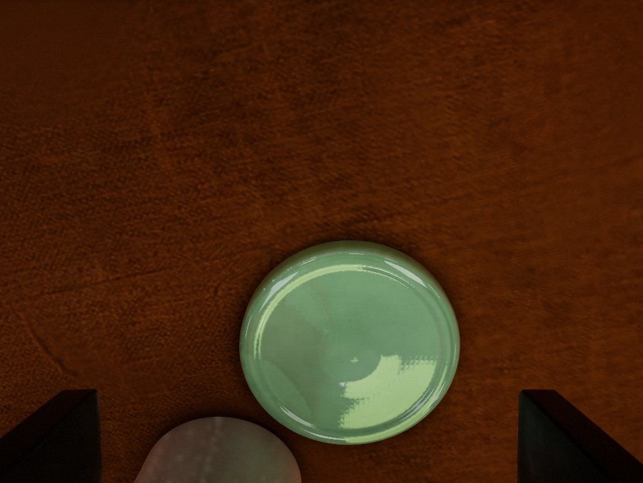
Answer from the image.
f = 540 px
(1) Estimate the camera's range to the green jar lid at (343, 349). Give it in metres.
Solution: 0.205 metres
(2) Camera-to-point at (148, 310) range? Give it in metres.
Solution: 0.212 metres
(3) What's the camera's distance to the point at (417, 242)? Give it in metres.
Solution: 0.202 metres
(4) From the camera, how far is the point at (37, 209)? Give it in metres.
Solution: 0.201 metres
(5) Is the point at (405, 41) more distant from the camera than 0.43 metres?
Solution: no
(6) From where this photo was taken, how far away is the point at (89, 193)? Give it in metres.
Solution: 0.199 metres
